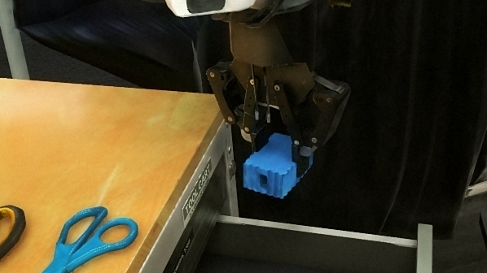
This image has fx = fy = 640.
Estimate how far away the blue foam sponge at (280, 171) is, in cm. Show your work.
Actual span: about 4.8 cm
Endpoints: (256, 152), (295, 183)
Apparent span = sqrt((295 - 256)^2 + (183 - 152)^2) = 50 px
Depth = focal length * actual span / apparent span = 640 * 4.8 / 50 = 61.4 cm
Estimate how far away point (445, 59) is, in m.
1.606
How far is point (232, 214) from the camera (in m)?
0.834
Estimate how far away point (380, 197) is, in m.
1.679
